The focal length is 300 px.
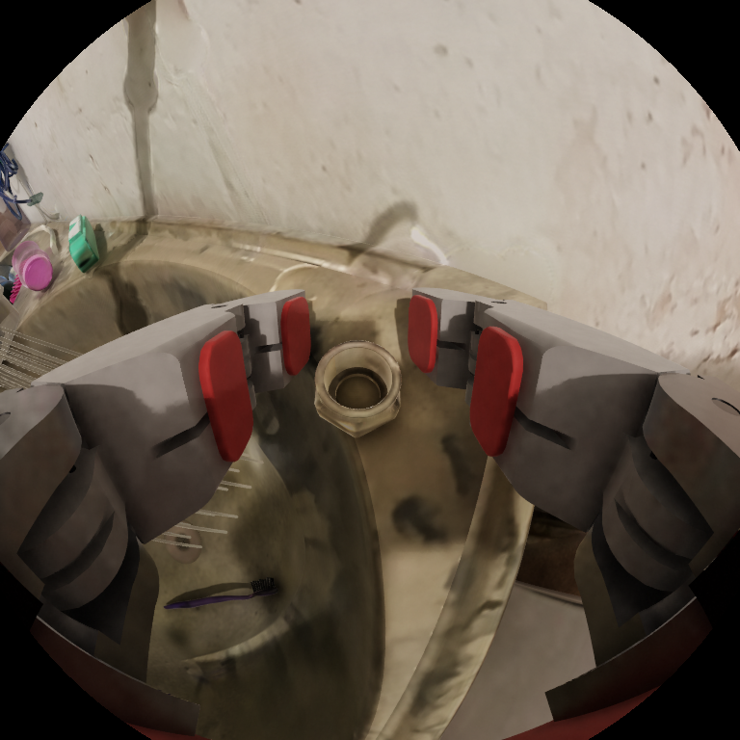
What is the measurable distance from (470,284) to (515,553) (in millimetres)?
153

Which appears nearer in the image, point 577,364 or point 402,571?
point 577,364

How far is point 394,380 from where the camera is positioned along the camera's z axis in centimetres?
13.0

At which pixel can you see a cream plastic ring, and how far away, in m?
[330,377], 0.144 m

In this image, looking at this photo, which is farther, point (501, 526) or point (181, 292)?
point (181, 292)

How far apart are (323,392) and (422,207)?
4.56 inches

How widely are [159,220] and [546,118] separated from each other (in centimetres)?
31.0

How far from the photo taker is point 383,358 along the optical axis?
0.448 ft

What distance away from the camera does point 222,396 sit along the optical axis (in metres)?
0.060

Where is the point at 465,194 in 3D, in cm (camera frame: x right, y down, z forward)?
(5.1, -9.3, 13.2)

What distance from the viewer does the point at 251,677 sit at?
0.165 m

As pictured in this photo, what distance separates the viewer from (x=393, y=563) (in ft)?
0.372

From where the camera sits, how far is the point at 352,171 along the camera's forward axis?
0.141 m

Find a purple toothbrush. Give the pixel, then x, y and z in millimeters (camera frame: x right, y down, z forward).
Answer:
[258, 587], at (-121, 236, 246)

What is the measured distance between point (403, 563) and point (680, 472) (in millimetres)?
122

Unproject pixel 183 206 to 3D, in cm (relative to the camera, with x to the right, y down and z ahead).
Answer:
(-16.5, -14.4, 19.7)

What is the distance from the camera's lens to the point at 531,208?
0.123m

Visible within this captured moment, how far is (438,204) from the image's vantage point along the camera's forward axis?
0.144 metres

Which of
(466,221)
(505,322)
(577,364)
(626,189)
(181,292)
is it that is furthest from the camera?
(181,292)
